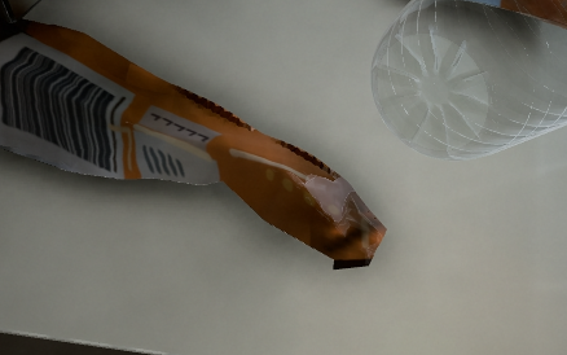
Between the point at (x=53, y=48) and the point at (x=237, y=33), the nearer to the camera turns out to be the point at (x=53, y=48).
Between the orange snack packet @ (x=84, y=113) and the point at (x=280, y=266), the nearer to the camera turns out to be the orange snack packet @ (x=84, y=113).
The z-distance from the camera to the point at (x=245, y=192) is 16 cm.
The distance from the camera to the point at (x=172, y=293) comes out to 16 cm.
From the lens, the point at (x=140, y=154) is about 15 cm away.
Measured from the camera, the point at (x=247, y=176) is 16 cm away.
The point at (x=247, y=176) and the point at (x=280, y=266) are 4 cm apart.
